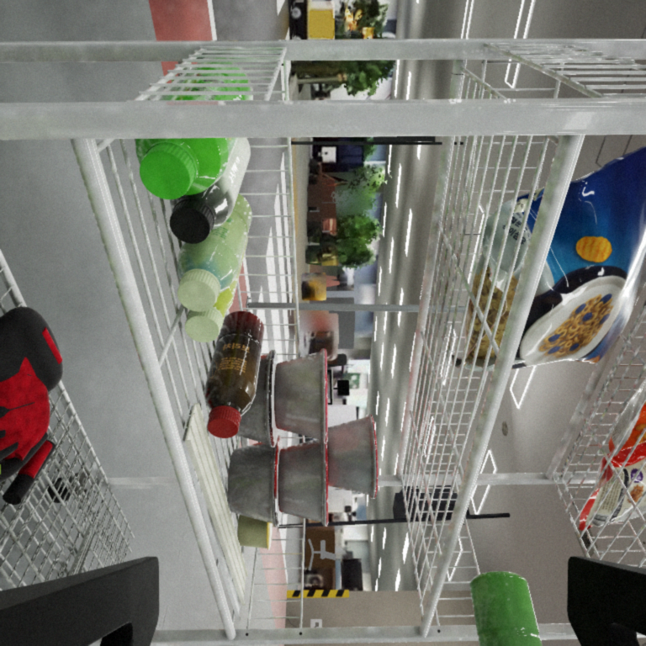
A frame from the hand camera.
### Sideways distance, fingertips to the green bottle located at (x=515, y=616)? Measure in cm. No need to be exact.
17 to the right

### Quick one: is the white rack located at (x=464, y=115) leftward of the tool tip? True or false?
false

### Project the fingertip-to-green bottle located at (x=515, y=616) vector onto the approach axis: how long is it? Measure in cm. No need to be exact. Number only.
34

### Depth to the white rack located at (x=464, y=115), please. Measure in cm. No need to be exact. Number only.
25

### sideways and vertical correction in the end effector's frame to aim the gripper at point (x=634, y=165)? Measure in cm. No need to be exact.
26 to the right / 18 up

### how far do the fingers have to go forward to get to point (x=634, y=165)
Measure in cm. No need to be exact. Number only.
31

